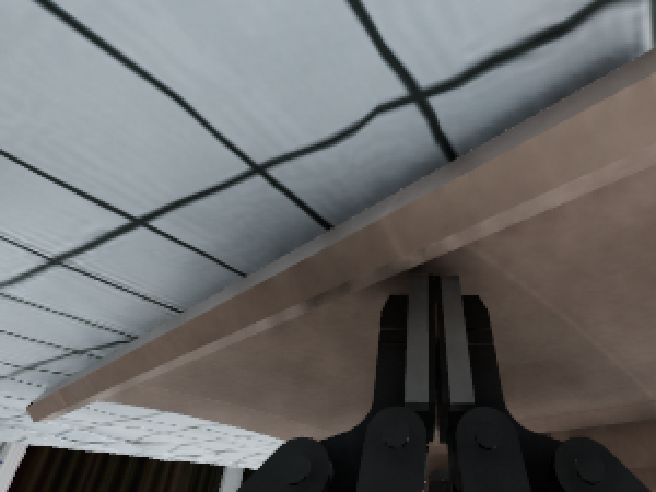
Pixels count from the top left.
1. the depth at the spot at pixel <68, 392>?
21.1 cm
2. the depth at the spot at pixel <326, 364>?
18.9 cm
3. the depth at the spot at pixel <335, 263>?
9.2 cm
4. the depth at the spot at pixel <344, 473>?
8.4 cm
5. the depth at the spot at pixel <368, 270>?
8.7 cm
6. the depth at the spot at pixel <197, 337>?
13.5 cm
